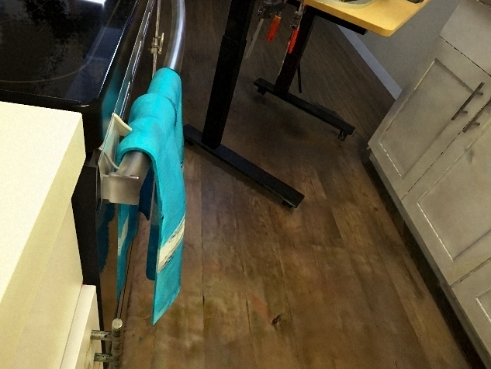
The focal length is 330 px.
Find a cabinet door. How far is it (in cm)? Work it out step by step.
Position in the image: (439, 117)
Opposite edges: (379, 163), (470, 60)
Size in pixels = √((470 − 379)² + (163 − 60)²) = 137 px
Physical size ≈ 56.7 cm
Distance from the camera = focal length × physical size ÷ size in pixels = 330 × 56.7 ÷ 137 = 136.6 cm
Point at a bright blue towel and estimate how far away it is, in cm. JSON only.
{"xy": [150, 127], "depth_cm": 32.5}
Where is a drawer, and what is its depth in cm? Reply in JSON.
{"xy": [487, 29], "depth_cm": 118.3}
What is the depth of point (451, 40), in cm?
133.1
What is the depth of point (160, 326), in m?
1.032
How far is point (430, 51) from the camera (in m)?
1.437
